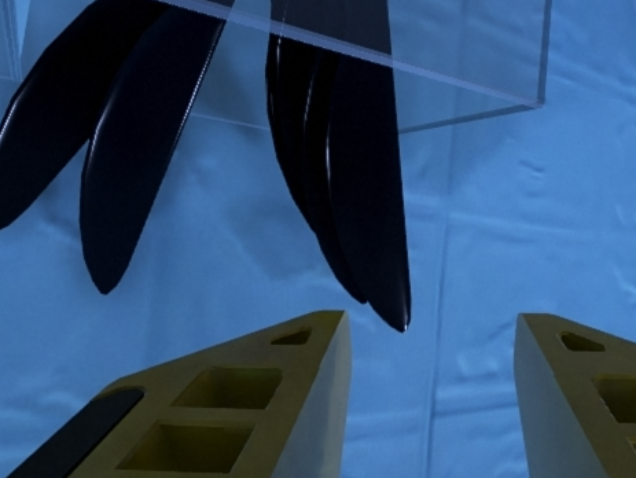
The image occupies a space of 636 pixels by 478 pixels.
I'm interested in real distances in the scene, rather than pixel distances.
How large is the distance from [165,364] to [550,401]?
1.96 inches

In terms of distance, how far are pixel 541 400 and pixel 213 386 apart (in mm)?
44

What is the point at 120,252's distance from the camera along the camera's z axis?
0.460ft

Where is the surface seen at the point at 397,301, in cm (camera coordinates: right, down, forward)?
(2.0, 1.4, 14.1)

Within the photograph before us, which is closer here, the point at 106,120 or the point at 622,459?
the point at 622,459

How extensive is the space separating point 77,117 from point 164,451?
0.080 meters

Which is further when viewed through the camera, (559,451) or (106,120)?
(106,120)

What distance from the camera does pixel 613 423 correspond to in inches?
2.35

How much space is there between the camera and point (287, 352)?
3.18 inches

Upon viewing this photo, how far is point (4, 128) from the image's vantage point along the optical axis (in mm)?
120

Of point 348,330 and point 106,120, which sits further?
point 106,120

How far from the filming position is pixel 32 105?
0.118 metres

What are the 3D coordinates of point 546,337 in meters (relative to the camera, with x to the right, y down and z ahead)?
(0.032, 0.013, 0.079)

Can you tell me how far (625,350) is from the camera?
0.074 meters

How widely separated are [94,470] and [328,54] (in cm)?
8.9

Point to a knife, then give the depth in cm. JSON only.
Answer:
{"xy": [361, 155], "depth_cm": 12.1}

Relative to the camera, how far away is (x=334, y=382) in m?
0.087

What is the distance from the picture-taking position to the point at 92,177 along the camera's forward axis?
0.421 feet
